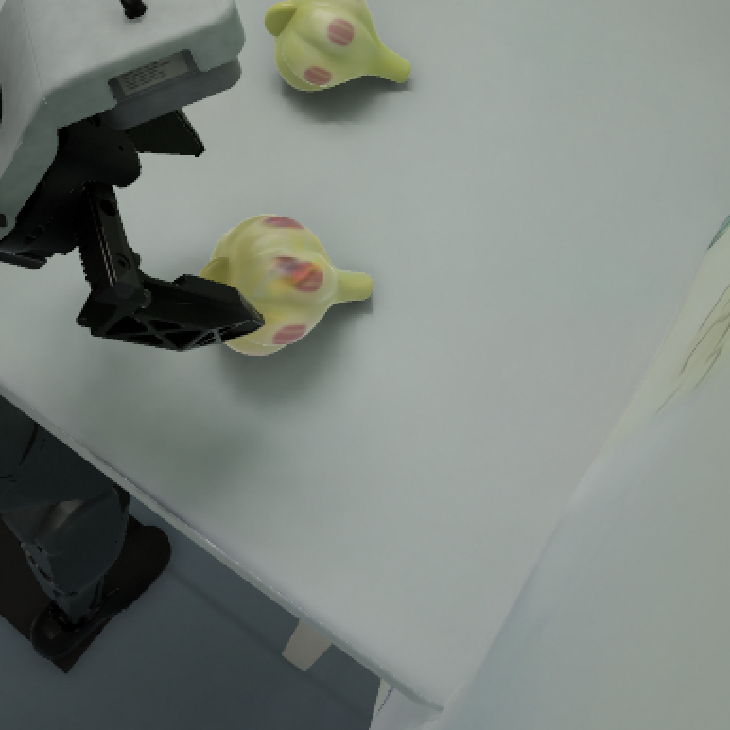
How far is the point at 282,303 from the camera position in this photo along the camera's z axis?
30.6 cm

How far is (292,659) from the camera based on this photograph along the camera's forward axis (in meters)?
0.961

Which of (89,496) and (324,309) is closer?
(324,309)

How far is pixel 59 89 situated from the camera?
18.2 centimetres

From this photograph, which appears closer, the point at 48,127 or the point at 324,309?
the point at 48,127

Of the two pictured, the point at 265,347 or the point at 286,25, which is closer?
the point at 265,347

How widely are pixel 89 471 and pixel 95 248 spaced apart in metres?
0.441

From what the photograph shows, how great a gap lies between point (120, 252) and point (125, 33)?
61 mm

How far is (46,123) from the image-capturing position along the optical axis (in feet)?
0.619

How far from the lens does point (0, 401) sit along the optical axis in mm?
460

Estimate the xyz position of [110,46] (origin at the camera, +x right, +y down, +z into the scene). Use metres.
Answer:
(-0.064, -0.080, 0.182)

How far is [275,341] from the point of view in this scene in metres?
0.314

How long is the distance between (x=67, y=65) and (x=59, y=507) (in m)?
0.536

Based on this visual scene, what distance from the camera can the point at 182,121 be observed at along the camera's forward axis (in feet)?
0.988

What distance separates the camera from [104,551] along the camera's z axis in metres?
0.764

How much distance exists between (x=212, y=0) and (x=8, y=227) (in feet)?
0.277

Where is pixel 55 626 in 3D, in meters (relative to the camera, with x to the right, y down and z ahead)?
(-0.371, 0.311, 0.904)
